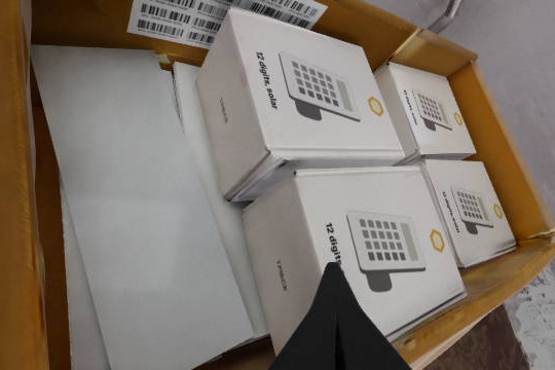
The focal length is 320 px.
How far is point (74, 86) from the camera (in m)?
0.24
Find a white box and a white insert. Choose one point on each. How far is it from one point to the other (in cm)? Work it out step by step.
White box: pixel (301, 106), depth ≈ 25.1 cm
White insert: pixel (122, 153), depth ≈ 24.2 cm
Offset across the image ≈ 13.9 cm
Depth offset = 25.1 - 24.2 = 0.9 cm
Distance = √(offset across the image² + depth offset²) = √(13.9² + 0.9²) = 13.9 cm
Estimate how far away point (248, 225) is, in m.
0.27
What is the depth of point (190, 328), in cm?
22.0
